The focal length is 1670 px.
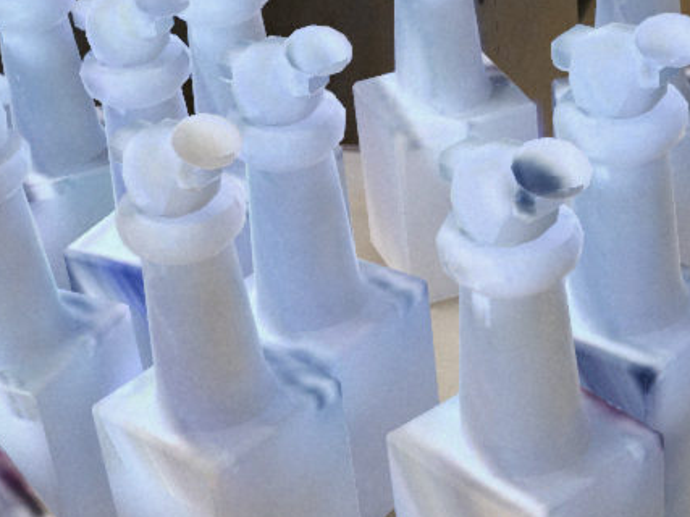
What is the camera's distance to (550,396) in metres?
0.194

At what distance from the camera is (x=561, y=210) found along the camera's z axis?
190 mm

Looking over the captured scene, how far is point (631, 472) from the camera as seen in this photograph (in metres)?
0.200

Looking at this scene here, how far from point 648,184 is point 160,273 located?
6.1 centimetres

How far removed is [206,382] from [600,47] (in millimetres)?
63

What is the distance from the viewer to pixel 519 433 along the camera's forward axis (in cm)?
19.5

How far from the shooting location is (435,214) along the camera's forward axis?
0.279 meters

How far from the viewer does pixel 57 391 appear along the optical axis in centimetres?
22.6

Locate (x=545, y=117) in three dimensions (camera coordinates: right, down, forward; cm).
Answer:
(8.0, -5.7, 68.1)

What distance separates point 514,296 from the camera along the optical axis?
0.610 ft

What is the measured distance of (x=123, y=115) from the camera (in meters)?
0.238

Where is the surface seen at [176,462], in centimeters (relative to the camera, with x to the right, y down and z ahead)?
(-2.1, 2.6, 20.8)

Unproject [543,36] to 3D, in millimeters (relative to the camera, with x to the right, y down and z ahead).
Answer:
(77, -87, 666)

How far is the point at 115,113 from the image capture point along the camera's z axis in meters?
0.239
